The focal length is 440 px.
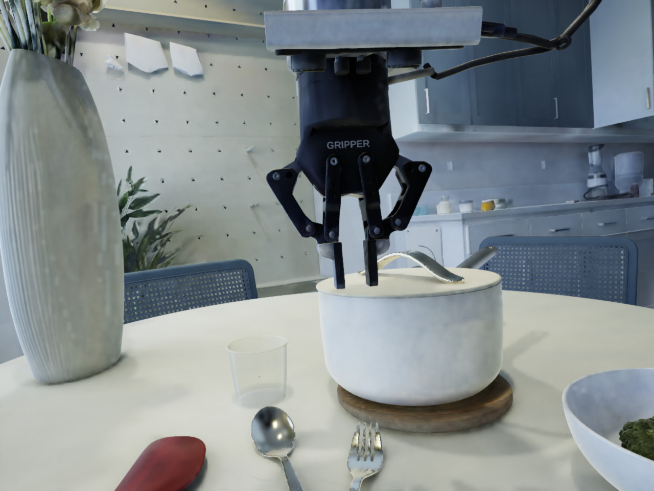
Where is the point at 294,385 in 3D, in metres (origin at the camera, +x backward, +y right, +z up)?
(-0.529, -0.040, -0.170)

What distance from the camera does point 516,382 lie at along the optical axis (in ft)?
1.623

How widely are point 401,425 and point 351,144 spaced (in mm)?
253

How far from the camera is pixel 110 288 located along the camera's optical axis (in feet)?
2.126

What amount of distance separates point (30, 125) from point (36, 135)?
0.014 m

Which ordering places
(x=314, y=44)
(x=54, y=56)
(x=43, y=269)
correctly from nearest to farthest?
(x=314, y=44)
(x=43, y=269)
(x=54, y=56)

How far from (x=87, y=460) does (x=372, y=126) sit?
0.379 m

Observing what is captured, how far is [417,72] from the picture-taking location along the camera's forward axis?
1.175 ft

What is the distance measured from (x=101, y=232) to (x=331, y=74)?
46.8 cm

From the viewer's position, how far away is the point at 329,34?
26.0 centimetres

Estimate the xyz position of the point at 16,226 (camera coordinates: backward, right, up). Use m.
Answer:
(-0.550, -0.391, 0.024)

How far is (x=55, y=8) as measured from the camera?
1.919ft

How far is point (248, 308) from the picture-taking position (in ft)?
3.419

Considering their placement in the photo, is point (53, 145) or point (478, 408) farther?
point (53, 145)

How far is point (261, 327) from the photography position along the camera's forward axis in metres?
0.842

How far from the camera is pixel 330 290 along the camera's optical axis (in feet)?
1.468
